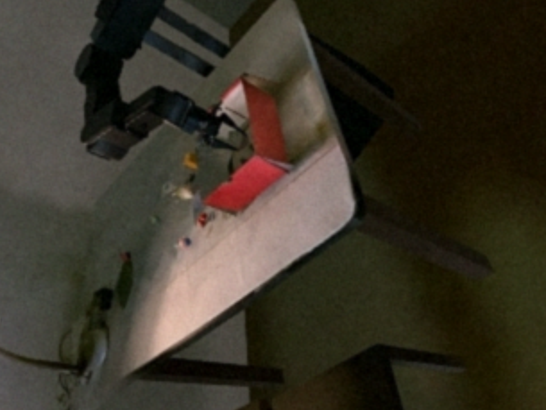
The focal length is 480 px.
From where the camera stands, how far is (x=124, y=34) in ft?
4.935

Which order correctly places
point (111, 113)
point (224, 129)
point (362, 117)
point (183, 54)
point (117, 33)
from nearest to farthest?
point (111, 113), point (224, 129), point (117, 33), point (183, 54), point (362, 117)

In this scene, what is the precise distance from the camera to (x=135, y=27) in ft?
4.936

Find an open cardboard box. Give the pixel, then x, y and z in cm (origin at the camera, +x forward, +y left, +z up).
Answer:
(267,167), at (109.4, 1.2, 8.6)

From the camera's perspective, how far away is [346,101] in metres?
1.824

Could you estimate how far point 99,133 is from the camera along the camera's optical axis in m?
1.252

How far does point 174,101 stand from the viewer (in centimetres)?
111.2

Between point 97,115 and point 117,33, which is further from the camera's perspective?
point 117,33

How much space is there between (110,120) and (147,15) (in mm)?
468

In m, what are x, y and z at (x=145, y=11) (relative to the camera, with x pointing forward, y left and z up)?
(1.490, 0.388, 0.593)

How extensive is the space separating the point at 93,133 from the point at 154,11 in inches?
19.05

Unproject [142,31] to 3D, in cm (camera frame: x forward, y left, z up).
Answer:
(151.8, 40.5, 54.2)

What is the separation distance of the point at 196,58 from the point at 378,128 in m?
0.767

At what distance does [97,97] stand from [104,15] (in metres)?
0.236

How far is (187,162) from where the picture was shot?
52.69 inches

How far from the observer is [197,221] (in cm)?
132.8

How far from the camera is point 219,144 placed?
1.160 meters
